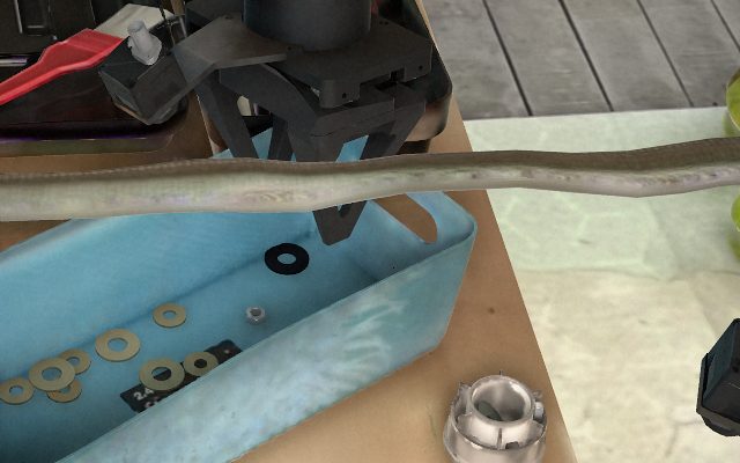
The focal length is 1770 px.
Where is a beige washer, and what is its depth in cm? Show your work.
Pixel: (145, 369)
Endpoints: (138, 375), (184, 375)
Apparent size = 184 - 138 = 46 px
True size ≈ 2.3 cm
Distance from the camera = focal length × true size / apparent size = 1770 × 2.3 / 46 = 88.5 cm
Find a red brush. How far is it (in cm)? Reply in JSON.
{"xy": [93, 46], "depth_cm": 96.4}
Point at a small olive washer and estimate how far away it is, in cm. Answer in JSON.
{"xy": [198, 373], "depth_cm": 88.1}
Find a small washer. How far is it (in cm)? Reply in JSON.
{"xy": [81, 367], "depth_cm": 87.8}
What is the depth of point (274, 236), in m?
0.955
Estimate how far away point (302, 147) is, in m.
0.771
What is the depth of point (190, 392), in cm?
77.5
